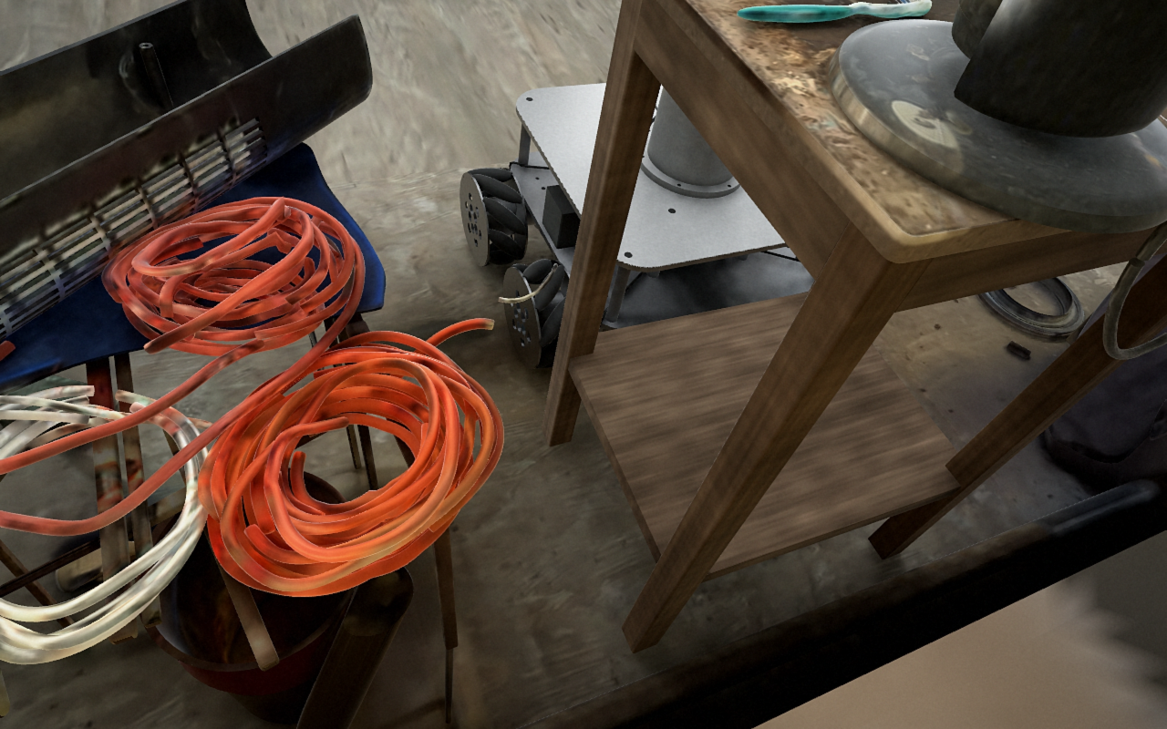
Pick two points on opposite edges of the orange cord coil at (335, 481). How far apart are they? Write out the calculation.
True span ≈ 17.0 cm
Edge pixels: (225, 569), (469, 376)
Apparent span = sqrt((469 - 225)^2 + (569 - 376)^2) = 311 px
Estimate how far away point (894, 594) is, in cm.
102.1
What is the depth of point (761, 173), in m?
0.495
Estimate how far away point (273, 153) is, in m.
0.546
